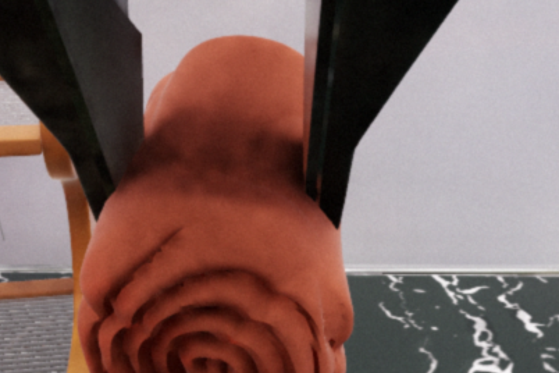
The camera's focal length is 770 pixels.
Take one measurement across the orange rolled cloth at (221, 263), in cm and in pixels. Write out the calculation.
Physical span ≈ 4.6 cm
Edges: (79, 285), (342, 245)
Span in pixels = √((342 - 79)² + (285 - 245)²) = 266 px
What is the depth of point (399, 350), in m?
0.479
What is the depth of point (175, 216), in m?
0.116
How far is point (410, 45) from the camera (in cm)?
11.2
